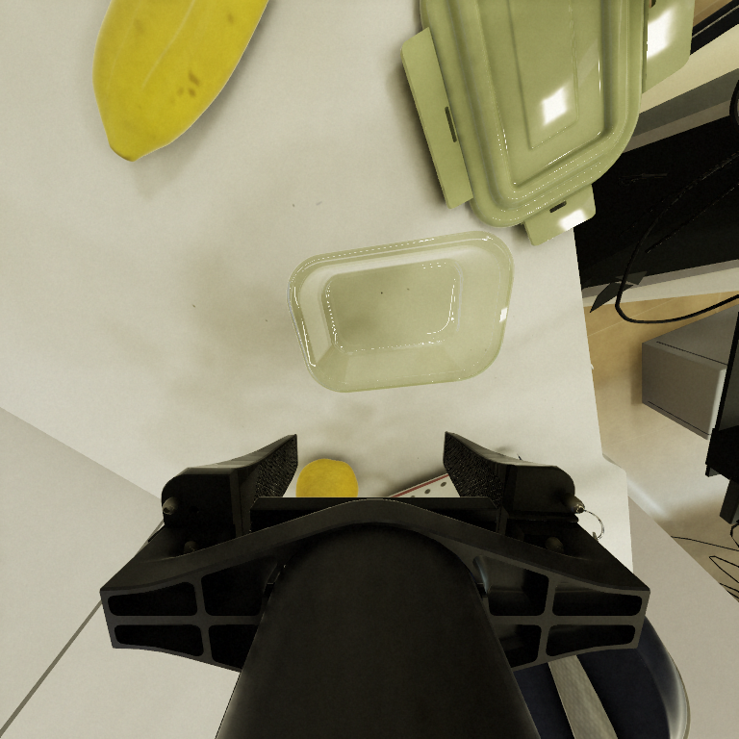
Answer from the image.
Relative to the jaws, the side-to-side position of the clear lunch box at column 434, row 299 is 5 cm right.
The side-to-side move that centers the gripper on the spot at column 388, row 468 is 2 cm right.
Seen from the wrist camera, the spot at column 279, row 168 is offset from the fingertips by 6 cm left.
To touch the spot at column 563, row 139, the robot must shift its gripper 12 cm right, 19 cm up and 1 cm forward.
Along where the gripper points, the separation between its tips and the spot at column 388, row 468 is 13 cm.
Aligning the fingers with the clear lunch box at column 434, row 299, as seen in the wrist camera, takes a vertical move of 11 cm up.
